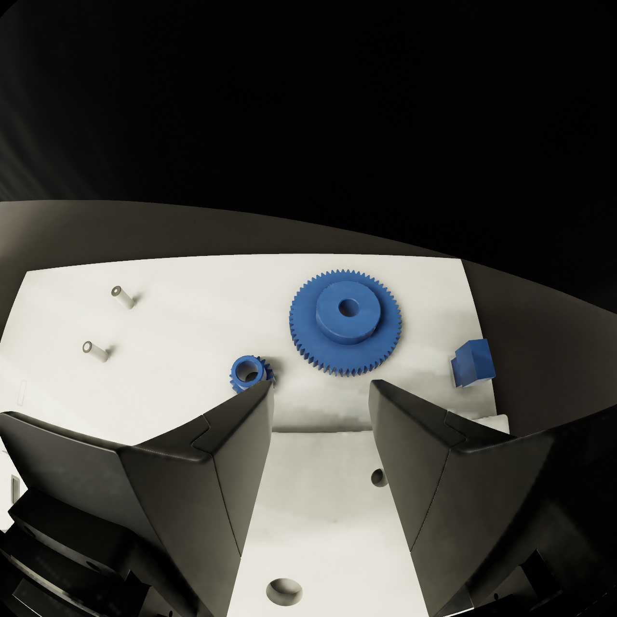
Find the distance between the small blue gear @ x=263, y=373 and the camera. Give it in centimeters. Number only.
13.3

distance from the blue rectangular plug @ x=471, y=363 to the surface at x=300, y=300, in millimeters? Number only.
98

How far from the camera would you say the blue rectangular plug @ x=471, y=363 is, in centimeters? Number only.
12.9

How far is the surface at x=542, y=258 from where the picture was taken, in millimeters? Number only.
555

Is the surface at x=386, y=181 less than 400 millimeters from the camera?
No

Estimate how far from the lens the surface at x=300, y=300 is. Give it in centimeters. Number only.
16.2

